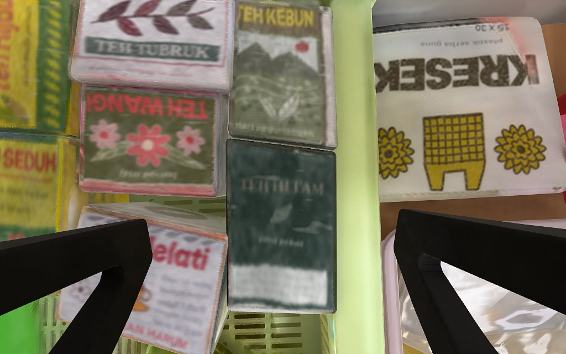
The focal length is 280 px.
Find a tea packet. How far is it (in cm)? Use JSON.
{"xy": [279, 246], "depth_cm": 12.4}
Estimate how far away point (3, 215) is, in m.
0.125
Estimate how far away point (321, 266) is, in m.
0.123
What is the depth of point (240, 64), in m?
0.133
